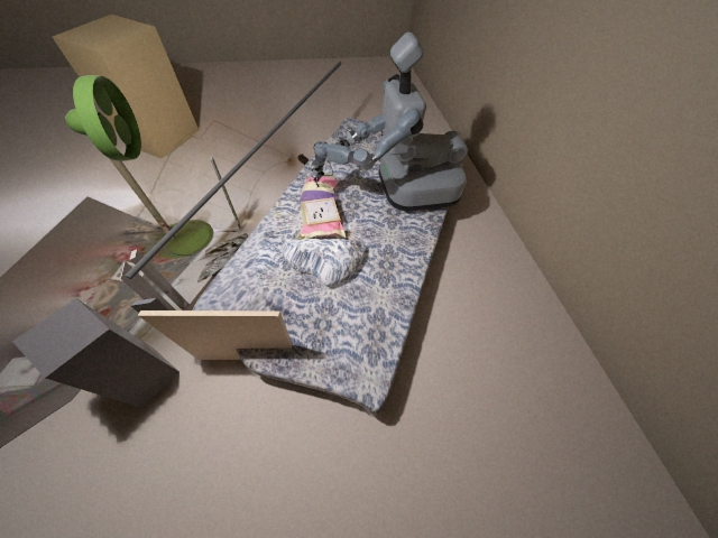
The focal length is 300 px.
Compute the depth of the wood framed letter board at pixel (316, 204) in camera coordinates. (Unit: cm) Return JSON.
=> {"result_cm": 217}
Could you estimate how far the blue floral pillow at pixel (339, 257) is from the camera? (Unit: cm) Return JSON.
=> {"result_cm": 191}
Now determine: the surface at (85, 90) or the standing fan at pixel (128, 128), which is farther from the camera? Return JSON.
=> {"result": "standing fan at pixel (128, 128)"}
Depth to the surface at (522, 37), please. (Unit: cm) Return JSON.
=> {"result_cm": 221}
